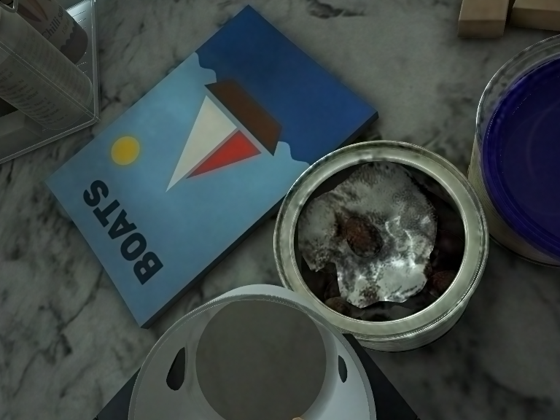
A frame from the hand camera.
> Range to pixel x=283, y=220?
194 millimeters
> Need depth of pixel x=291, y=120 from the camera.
275 millimeters
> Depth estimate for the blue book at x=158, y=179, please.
288 millimeters
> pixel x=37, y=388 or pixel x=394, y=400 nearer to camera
pixel x=394, y=400
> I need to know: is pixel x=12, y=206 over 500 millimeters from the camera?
no
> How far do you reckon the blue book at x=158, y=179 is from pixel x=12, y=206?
141 millimeters
